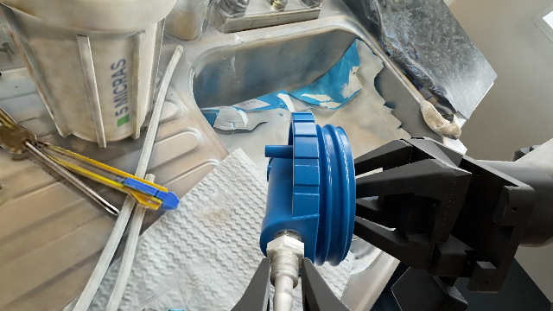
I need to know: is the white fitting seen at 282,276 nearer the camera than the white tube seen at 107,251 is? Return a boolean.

true

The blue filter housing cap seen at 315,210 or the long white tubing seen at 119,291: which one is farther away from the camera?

long white tubing

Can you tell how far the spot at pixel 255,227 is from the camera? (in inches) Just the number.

11.7

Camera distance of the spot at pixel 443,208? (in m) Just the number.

0.144

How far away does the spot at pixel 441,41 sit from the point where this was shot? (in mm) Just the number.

907

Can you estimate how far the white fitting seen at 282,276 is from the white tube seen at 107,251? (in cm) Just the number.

18.3

